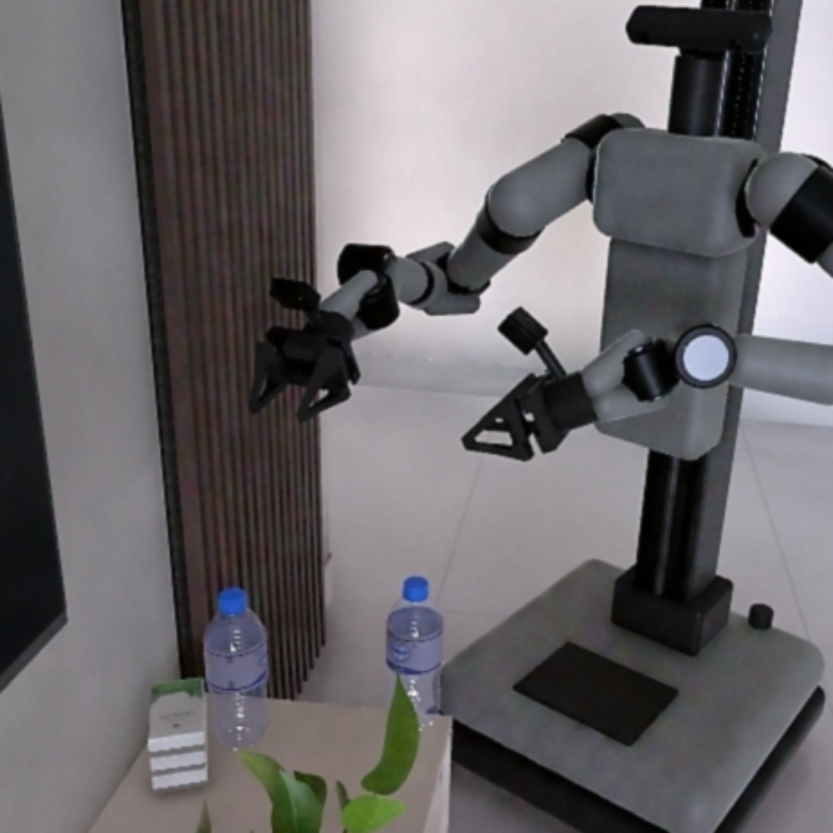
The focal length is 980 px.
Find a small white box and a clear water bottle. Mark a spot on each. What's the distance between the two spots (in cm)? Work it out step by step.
Small white box: at (172, 714), depth ≈ 107.6 cm
Clear water bottle: at (228, 693), depth ≈ 109.9 cm
Difference across the image ≈ 5.6 cm
Depth difference = 109.9 - 107.6 = 2.3 cm
Straight-line distance = √(difference across the image² + depth difference²) = √(5.6² + 2.3²) = 6.1 cm
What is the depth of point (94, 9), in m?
0.889
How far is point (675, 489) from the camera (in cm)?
146.5
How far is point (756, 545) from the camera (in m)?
2.297
